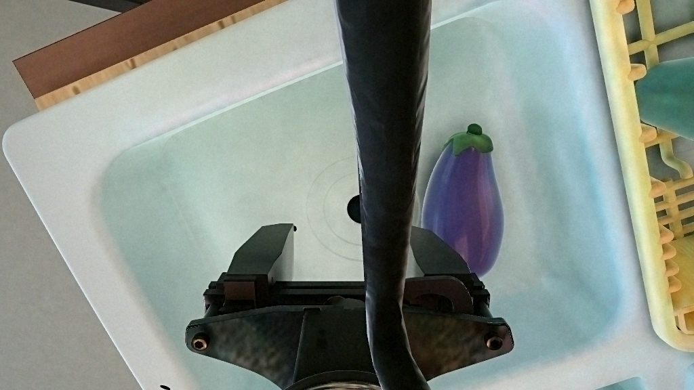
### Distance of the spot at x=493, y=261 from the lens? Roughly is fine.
About 22 centimeters.

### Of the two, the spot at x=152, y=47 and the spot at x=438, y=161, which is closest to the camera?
The spot at x=438, y=161.

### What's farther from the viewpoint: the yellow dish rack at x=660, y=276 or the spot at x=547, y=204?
The spot at x=547, y=204.

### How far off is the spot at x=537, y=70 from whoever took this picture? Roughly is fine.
About 20 centimeters.

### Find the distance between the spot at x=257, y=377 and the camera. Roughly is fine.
About 26 centimeters.

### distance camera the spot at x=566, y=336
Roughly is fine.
About 22 centimeters.

